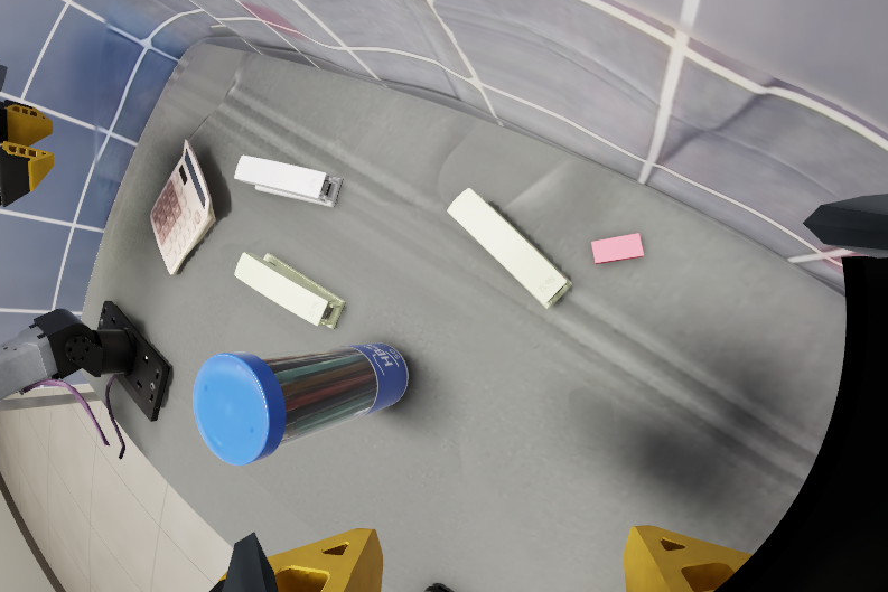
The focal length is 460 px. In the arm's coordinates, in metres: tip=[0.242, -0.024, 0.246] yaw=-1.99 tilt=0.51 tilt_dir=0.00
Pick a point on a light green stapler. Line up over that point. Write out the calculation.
Light green stapler: pixel (527, 268)
Spot straight below the gripper: (572, 385)
Offset right in the image ≈ -0.034 m
Offset up in the image ≈ 0.098 m
Image right, in the arm's axes = (cos(yaw), sin(yaw)) = (cos(-1.99), sin(-1.99)) = (-0.407, -0.913)
Image up, in the arm's axes = (-sin(yaw), cos(yaw)) = (0.913, -0.407)
Move = offset right × image right + offset up × image up = -0.034 × (-0.407, -0.913) + 0.098 × (0.913, -0.407) = (0.103, -0.009) m
Goal = tip + move = (0.242, -0.024) + (0.103, -0.009) = (0.345, -0.033) m
Length of the move = √(0.103² + (-0.009)²) = 0.103 m
Lined up before moving (within 0.02 m)? 0.103 ≥ 0.02, so no
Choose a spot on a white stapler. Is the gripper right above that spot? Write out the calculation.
White stapler: pixel (326, 185)
Spot straight below the gripper: (572, 385)
Offset right in the image ≈ -0.239 m
Offset up in the image ≈ 0.192 m
Image right, in the arm's axes = (cos(yaw), sin(yaw)) = (cos(-1.99), sin(-1.99)) = (-0.407, -0.913)
Image up, in the arm's axes = (-sin(yaw), cos(yaw)) = (0.913, -0.407)
Move = offset right × image right + offset up × image up = -0.239 × (-0.407, -0.913) + 0.192 × (0.913, -0.407) = (0.273, 0.140) m
Goal = tip + move = (0.242, -0.024) + (0.273, 0.140) = (0.515, 0.116) m
Length of the move = √(0.273² + 0.140²) = 0.307 m
Lined up (within 0.02 m)? 0.307 ≥ 0.02, so no
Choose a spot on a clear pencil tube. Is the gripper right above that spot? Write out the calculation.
Clear pencil tube: pixel (339, 395)
Spot straight below the gripper: (572, 385)
Offset right in the image ≈ -0.152 m
Offset up in the image ≈ 0.002 m
Image right, in the arm's axes = (cos(yaw), sin(yaw)) = (cos(-1.99), sin(-1.99)) = (-0.407, -0.913)
Image up, in the arm's axes = (-sin(yaw), cos(yaw)) = (0.913, -0.407)
Move = offset right × image right + offset up × image up = -0.152 × (-0.407, -0.913) + 0.002 × (0.913, -0.407) = (0.064, 0.138) m
Goal = tip + move = (0.242, -0.024) + (0.064, 0.138) = (0.306, 0.114) m
Length of the move = √(0.064² + 0.138²) = 0.152 m
Lined up (within 0.02 m)? 0.152 ≥ 0.02, so no
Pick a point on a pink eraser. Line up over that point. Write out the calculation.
Pink eraser: pixel (628, 245)
Spot straight below the gripper: (572, 385)
Offset right in the image ≈ 0.050 m
Offset up in the image ≈ 0.120 m
Image right, in the arm's axes = (cos(yaw), sin(yaw)) = (cos(-1.99), sin(-1.99)) = (-0.407, -0.913)
Image up, in the arm's axes = (-sin(yaw), cos(yaw)) = (0.913, -0.407)
Move = offset right × image right + offset up × image up = 0.050 × (-0.407, -0.913) + 0.120 × (0.913, -0.407) = (0.089, -0.094) m
Goal = tip + move = (0.242, -0.024) + (0.089, -0.094) = (0.331, -0.118) m
Length of the move = √(0.089² + (-0.094)²) = 0.129 m
Lined up before moving (within 0.02 m)? 0.129 ≥ 0.02, so no
